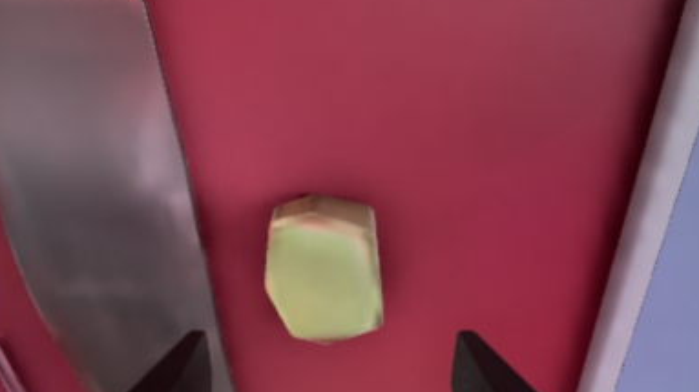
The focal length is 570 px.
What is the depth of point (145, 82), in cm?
11.5
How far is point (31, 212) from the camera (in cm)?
12.9
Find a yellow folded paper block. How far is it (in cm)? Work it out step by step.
Position in the image: (320, 283)
Edge pixels: (264, 274), (379, 265)
Span in the image = √((379 − 264)² + (274 − 265)²) = 115 px
Actual span ≈ 2.7 cm
Depth = focal length × actual span / span in the image = 570 × 2.7 / 115 = 13.4 cm
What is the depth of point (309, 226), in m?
0.123
